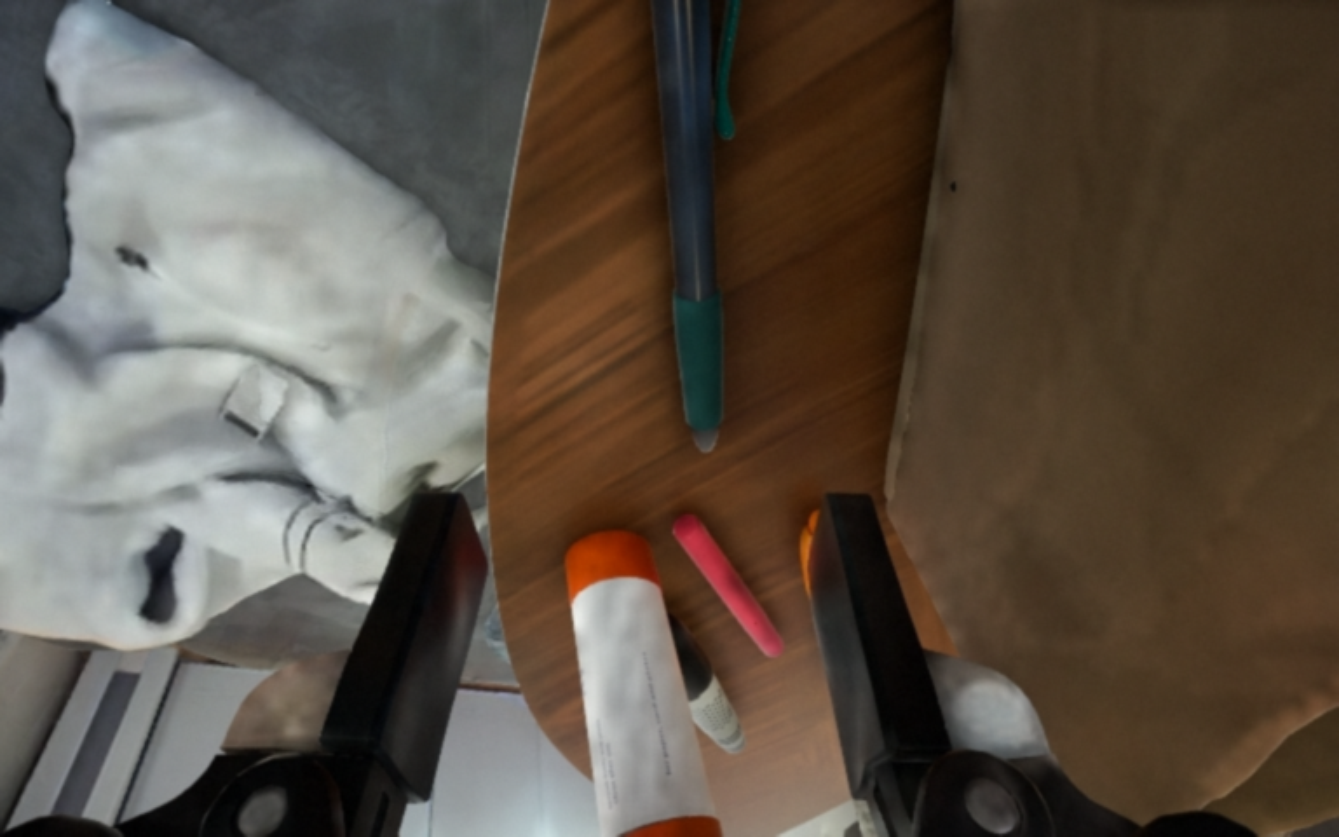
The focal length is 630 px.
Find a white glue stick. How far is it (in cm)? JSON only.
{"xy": [649, 768], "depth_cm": 14.3}
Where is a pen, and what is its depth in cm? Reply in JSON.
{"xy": [693, 171], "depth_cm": 11.2}
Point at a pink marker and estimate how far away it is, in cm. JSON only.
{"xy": [743, 602], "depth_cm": 21.8}
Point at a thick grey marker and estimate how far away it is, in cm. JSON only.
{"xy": [719, 708], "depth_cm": 25.9}
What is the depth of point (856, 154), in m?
0.13
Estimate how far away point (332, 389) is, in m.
0.61
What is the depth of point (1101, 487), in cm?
9.0
